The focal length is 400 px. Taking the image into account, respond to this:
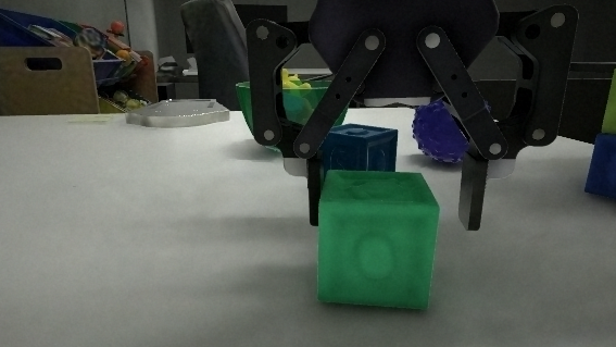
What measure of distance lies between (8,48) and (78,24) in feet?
2.12

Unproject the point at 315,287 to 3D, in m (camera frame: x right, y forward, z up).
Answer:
(0.004, 0.210, -0.061)

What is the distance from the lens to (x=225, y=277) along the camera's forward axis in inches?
8.60

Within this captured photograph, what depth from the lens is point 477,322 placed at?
18.4cm

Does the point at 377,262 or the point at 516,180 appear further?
the point at 516,180

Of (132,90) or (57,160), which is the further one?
(132,90)

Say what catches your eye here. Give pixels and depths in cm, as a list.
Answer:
- silver metal plate (217, 112): 73.1 cm
- green cube (365, 230): 18.6 cm

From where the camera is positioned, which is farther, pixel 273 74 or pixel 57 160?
pixel 57 160

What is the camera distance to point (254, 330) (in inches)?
6.96

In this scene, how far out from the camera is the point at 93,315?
18.5 centimetres

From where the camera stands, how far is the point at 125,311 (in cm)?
18.8

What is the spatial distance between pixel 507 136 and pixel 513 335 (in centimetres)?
8.9

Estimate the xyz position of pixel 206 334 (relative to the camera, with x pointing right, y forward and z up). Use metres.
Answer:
(-0.045, 0.173, -0.072)

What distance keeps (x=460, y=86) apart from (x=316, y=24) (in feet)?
0.23

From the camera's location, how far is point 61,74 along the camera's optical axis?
3.656ft

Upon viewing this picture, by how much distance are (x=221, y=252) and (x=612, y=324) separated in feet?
0.67

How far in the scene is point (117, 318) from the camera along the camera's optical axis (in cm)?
18.4

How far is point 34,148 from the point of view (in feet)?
1.73
